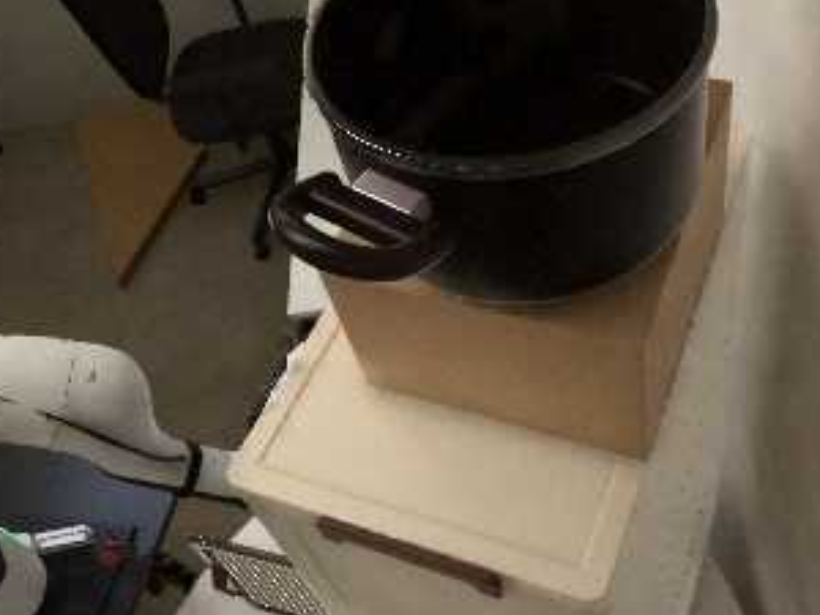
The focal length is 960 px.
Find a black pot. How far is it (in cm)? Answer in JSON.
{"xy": [452, 124], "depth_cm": 71.3}
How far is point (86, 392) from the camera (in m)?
0.94
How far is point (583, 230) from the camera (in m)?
0.55
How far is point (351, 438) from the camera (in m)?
0.73
